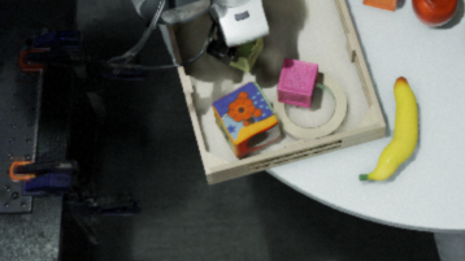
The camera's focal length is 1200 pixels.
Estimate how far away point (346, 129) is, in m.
1.843
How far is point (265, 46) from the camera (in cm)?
189.0
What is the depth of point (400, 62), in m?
1.883
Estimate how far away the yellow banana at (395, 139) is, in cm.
189.7
